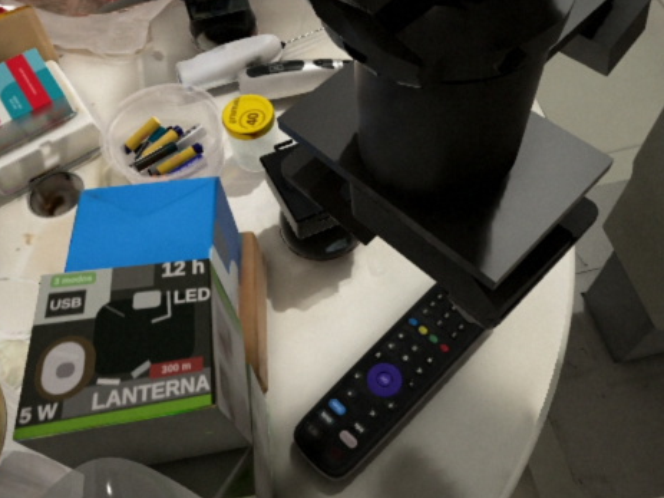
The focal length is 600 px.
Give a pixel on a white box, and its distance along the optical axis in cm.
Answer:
[16,170], 51.2 cm

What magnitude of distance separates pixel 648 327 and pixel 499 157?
72.7 centimetres

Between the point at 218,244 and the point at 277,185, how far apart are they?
7.3 cm

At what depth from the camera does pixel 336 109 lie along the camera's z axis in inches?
9.00

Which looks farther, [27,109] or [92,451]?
[27,109]

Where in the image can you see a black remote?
(382,409)

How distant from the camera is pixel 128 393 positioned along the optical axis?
0.27 meters

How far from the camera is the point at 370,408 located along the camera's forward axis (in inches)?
15.55

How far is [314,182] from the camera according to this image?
24.8cm

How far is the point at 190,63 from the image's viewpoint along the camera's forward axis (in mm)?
558

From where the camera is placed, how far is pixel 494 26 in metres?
0.15

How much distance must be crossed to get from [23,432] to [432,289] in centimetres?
27.7

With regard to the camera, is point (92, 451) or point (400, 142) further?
point (92, 451)

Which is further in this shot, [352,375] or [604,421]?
[604,421]

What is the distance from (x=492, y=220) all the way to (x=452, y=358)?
0.23 meters

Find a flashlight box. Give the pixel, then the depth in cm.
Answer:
[237, 478], 31.9 cm

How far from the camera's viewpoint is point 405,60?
0.471 feet

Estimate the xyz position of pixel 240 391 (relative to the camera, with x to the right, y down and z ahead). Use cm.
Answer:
(-4.9, 7.6, 32.0)

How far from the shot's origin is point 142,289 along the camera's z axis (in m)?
0.29

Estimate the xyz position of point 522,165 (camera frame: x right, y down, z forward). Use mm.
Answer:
(66, -29, 209)
